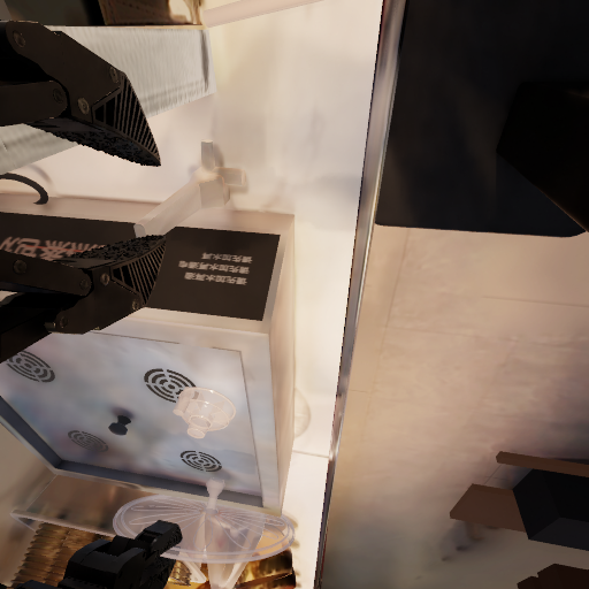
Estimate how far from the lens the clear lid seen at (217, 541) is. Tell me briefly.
Maybe 18.0 in.

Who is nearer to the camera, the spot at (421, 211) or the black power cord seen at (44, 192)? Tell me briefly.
Looks like the black power cord seen at (44, 192).

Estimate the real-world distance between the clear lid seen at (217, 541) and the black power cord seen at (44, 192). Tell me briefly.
Around 20.4 in.

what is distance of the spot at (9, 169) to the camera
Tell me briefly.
5.3 in.

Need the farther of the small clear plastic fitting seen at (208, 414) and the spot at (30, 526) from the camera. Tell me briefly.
I think the spot at (30, 526).

